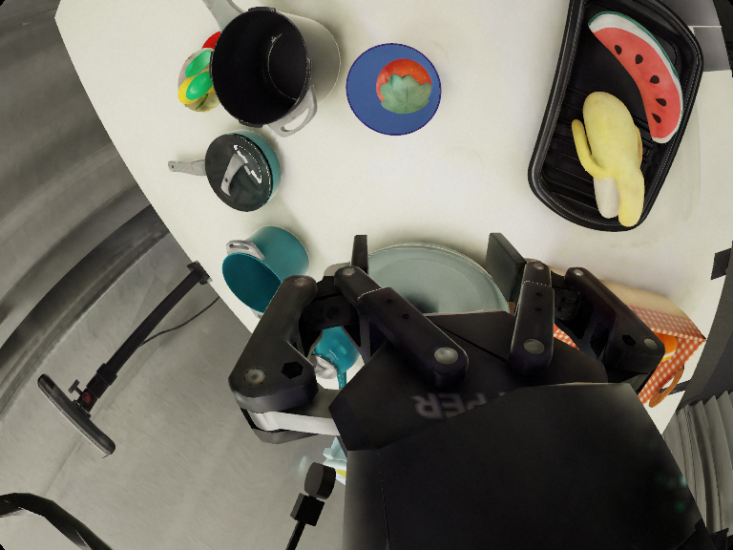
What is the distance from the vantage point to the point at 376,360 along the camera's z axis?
0.277 feet

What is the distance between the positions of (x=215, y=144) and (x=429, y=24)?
29.2 cm

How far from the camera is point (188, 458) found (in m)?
0.810

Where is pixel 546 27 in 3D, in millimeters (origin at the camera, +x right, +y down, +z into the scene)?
(167, -230, 192)

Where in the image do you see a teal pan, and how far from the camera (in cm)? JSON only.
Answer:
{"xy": [233, 173], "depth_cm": 35.4}

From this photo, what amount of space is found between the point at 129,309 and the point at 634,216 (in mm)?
1171

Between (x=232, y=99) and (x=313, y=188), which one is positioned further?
(x=313, y=188)

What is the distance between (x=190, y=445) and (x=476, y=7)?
4.111 ft

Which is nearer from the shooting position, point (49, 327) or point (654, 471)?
point (654, 471)

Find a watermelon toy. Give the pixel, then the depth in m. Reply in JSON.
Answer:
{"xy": [626, 49], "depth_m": 0.145}

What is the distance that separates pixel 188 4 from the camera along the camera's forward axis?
0.252 meters

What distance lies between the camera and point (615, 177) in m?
0.206

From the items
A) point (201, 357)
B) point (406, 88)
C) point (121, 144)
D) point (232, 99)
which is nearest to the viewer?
point (406, 88)

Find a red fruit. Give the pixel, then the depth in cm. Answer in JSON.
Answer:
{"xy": [401, 95], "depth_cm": 24.0}

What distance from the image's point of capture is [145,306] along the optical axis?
846 millimetres

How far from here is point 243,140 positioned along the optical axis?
33.6 cm

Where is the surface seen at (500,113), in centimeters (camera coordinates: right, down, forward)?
(13.4, -16.1, 26.4)

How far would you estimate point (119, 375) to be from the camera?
72.3cm

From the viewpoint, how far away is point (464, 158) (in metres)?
0.308

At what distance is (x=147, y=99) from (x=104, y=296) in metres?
0.683

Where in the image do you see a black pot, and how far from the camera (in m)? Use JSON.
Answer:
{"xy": [262, 58], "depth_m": 0.287}

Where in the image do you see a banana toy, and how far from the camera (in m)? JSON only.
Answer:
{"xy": [608, 148], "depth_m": 0.197}
